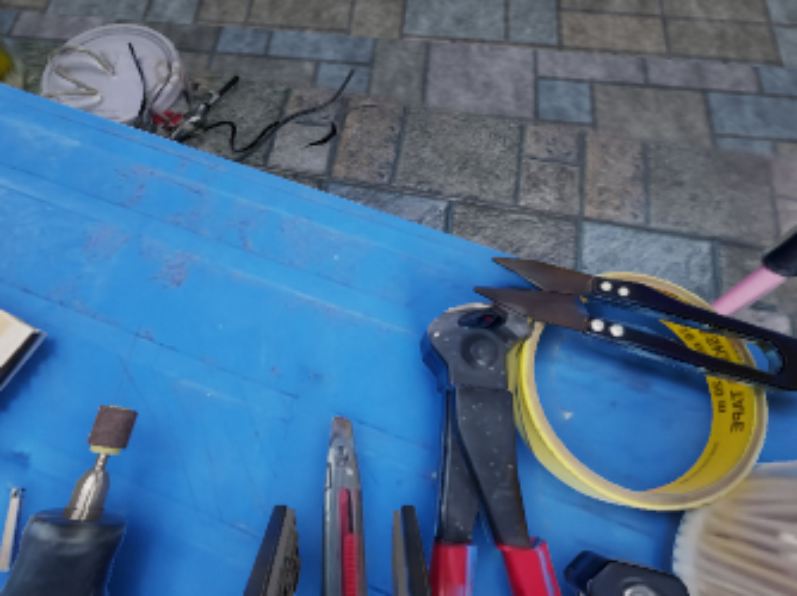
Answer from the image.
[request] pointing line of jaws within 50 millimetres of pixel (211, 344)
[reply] no
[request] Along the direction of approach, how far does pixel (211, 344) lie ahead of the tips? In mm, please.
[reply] The forward offset of pixel (211, 344) from the gripper's fingertips along the gripper's pointing direction is 64 millimetres.
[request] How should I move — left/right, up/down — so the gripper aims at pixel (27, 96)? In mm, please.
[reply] Aligning the claw with pixel (27, 96) in the gripper's own frame takes 173 millimetres to the left and 141 millimetres up.
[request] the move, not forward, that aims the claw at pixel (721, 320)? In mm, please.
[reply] Aiming the tool tip at pixel (721, 320) without moving forward requires 134 millimetres to the right and 55 millimetres up.
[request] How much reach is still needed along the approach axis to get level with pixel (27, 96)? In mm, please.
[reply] The gripper's remaining advance to be level with pixel (27, 96) is 153 millimetres.
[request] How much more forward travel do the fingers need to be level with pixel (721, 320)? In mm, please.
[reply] Along where the gripper points, the separation between its tips and pixel (721, 320) is 44 millimetres.
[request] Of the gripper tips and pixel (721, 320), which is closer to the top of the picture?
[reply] Pixel (721, 320) is closer to the top edge than the gripper tips.
